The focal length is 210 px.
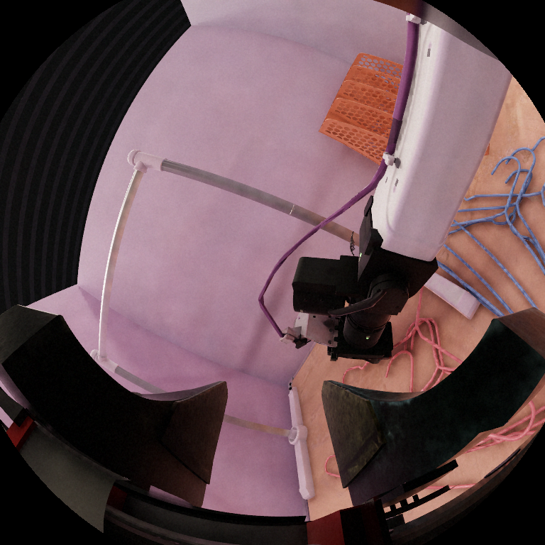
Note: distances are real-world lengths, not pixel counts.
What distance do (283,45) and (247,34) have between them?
0.156m

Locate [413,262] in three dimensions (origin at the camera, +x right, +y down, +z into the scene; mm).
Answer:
(104, -7, 134)

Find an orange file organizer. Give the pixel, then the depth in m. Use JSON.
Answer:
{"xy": [348, 119], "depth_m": 0.467}

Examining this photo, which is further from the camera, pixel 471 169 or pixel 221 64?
pixel 221 64

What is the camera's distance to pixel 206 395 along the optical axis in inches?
3.14

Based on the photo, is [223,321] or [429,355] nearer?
[429,355]

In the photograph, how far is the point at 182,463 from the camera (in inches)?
1.89

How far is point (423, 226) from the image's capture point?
4.50 inches

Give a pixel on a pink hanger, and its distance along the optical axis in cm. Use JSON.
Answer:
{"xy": [451, 355], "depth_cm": 17.7}

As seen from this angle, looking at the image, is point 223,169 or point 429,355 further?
point 223,169

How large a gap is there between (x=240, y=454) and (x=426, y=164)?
622 millimetres

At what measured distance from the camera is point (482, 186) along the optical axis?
216 mm

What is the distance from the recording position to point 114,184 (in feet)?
1.846

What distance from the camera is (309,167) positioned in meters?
0.574

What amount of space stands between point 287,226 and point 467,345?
52.8 centimetres

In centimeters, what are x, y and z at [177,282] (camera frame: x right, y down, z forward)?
(-30.5, 3.1, 64.4)

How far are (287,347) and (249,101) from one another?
0.822m

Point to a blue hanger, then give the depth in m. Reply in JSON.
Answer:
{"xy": [502, 213], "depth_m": 0.160}

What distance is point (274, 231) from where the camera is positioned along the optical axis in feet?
2.019

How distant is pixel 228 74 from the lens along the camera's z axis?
489mm
